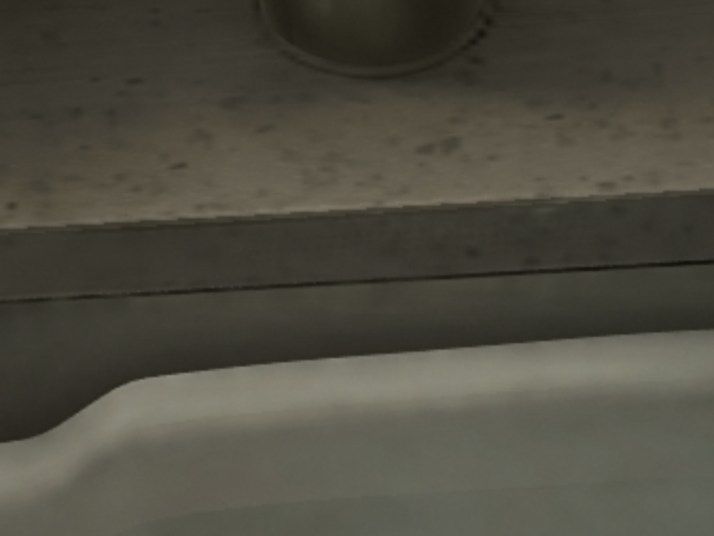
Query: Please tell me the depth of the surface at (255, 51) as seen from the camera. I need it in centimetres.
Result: approx. 68.8 cm
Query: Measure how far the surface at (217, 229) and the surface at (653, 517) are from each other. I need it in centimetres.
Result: approx. 9.8 cm
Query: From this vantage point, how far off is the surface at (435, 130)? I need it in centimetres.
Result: approx. 67.0 cm
